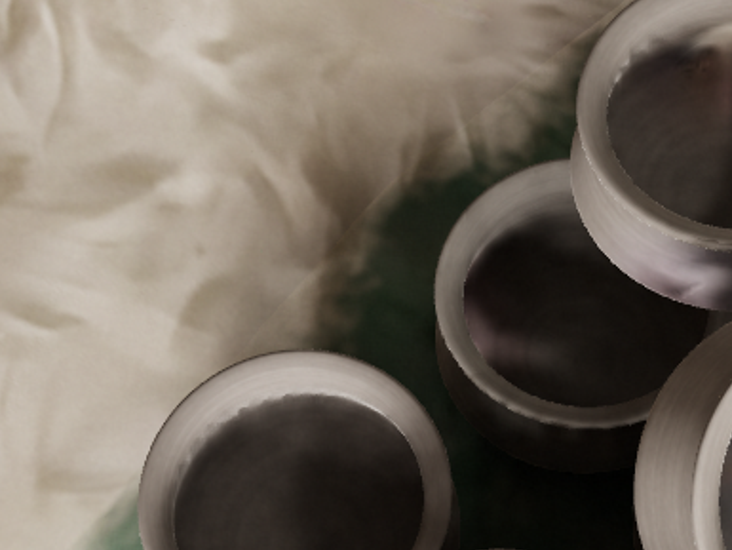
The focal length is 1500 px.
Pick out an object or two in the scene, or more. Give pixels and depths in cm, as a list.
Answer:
- grey pot (719, 71): 90.0 cm

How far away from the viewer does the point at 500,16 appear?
110.0 cm

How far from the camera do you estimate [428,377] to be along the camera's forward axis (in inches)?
38.41

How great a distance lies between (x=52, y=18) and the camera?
1.139 m

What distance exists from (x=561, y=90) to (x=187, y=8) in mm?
285

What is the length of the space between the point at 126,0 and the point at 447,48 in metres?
0.245

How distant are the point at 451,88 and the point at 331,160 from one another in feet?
0.331

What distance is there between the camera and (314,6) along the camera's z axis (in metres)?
1.119

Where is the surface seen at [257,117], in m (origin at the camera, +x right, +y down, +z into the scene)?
(-0.077, -0.112, 1.081)

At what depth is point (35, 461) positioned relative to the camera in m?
0.975

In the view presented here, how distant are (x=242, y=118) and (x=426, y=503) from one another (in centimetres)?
36.7

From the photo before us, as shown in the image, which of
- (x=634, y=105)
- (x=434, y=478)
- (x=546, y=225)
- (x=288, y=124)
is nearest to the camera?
(x=434, y=478)

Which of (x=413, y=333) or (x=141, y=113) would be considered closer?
(x=413, y=333)

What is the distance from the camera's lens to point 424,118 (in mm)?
1067

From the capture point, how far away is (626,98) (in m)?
0.892

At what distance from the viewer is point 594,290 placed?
97.7cm

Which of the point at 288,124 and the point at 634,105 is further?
the point at 288,124

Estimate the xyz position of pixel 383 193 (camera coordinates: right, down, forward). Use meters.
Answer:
(0.012, -0.056, 1.042)
